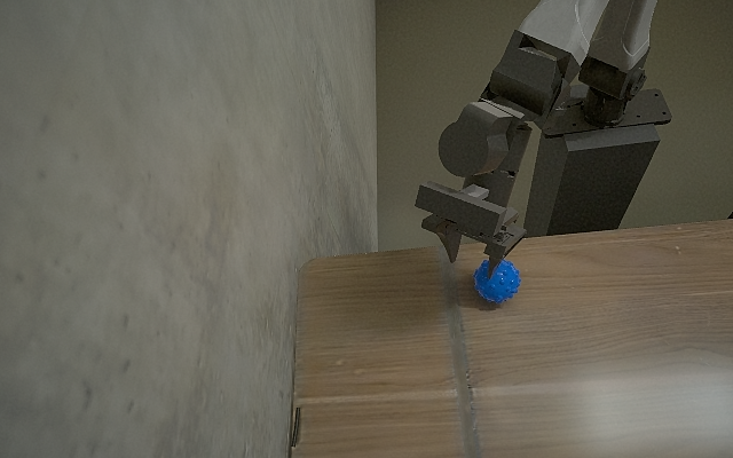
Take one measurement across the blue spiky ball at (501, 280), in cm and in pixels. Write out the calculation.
Physical size ≈ 6.2 cm
Edge pixels: (475, 282), (521, 279)
Apparent size = √((521 - 475)² + (282 - 279)²) = 46 px
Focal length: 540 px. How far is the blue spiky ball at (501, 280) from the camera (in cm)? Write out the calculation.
Distance = focal length × physical size / apparent size = 540 × 6.2 / 46 = 72.8 cm
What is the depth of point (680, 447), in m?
0.62
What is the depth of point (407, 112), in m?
2.12
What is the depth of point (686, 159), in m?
1.82
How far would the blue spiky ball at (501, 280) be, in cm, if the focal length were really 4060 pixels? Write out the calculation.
Distance = focal length × physical size / apparent size = 4060 × 6.2 / 46 = 547.2 cm
